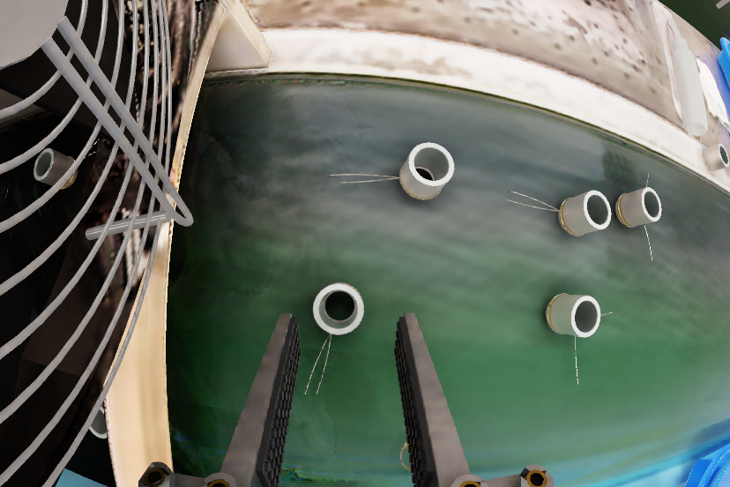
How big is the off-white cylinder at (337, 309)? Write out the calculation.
True size: about 2.5 cm
Opposite edges: (320, 327), (356, 291)
Size in pixels = sqrt((356 - 320)^2 + (327 - 291)^2) = 51 px
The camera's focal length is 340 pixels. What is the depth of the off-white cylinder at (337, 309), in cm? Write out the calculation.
Distance from the camera = focal length * true size / size in pixels = 340 * 2.5 / 51 = 16.7 cm
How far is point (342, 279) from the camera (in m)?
0.20
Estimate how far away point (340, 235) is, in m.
0.20
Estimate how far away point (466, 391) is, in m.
0.20
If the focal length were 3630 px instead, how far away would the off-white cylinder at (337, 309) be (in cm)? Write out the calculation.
Distance from the camera = focal length * true size / size in pixels = 3630 * 2.5 / 51 = 177.9 cm
